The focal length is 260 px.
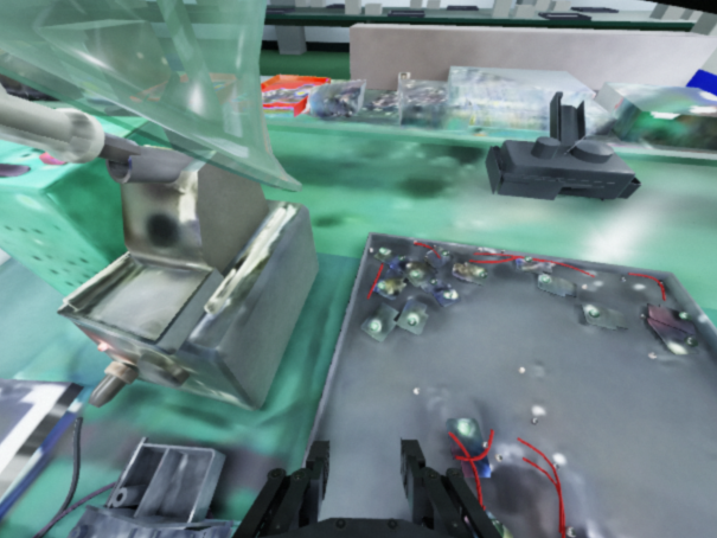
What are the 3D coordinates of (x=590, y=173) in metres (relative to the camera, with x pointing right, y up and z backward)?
(0.325, 0.134, -0.357)

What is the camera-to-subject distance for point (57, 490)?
0.577 ft

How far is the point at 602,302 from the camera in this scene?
0.254 meters

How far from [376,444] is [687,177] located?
0.652 meters

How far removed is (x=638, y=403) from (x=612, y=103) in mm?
704

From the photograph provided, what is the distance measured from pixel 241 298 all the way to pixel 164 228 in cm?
6.1

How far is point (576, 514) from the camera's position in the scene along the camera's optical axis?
6.15 inches

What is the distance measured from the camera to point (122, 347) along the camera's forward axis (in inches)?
6.95

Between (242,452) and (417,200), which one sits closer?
(242,452)

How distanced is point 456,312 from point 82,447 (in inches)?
12.11

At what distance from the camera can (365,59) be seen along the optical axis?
2.362 ft

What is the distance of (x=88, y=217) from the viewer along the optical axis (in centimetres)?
17.4

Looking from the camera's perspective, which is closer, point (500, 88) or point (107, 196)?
point (107, 196)

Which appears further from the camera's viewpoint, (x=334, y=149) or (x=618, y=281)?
(x=334, y=149)

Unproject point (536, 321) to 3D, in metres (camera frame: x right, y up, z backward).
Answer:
(0.166, -0.049, -0.242)

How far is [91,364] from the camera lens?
231 millimetres

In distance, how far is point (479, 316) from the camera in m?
0.246
